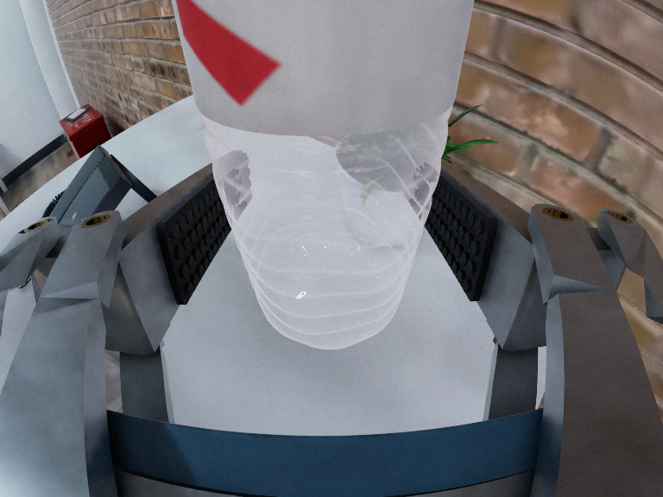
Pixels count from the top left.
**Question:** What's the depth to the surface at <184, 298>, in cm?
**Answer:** 6.7 cm.

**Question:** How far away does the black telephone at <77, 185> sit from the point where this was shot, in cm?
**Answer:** 31.3 cm.

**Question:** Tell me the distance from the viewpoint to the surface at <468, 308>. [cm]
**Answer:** 30.4 cm.

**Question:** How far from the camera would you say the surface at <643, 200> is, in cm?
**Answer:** 22.3 cm.

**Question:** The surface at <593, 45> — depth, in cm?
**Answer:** 18.5 cm.

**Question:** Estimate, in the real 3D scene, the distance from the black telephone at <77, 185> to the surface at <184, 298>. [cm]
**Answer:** 38.6 cm.

